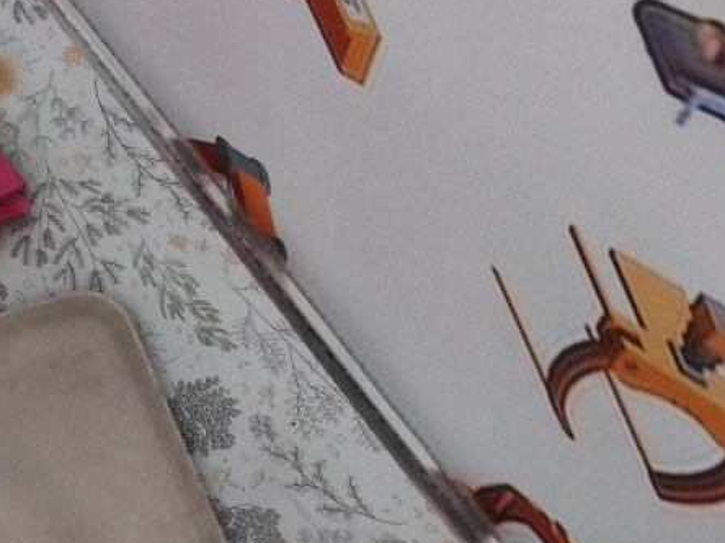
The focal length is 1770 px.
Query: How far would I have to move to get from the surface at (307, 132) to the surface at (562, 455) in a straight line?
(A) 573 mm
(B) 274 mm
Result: B
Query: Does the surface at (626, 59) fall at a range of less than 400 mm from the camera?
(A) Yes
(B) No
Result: B
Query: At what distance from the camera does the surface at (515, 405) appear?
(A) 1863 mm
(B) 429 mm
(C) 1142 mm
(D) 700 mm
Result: C
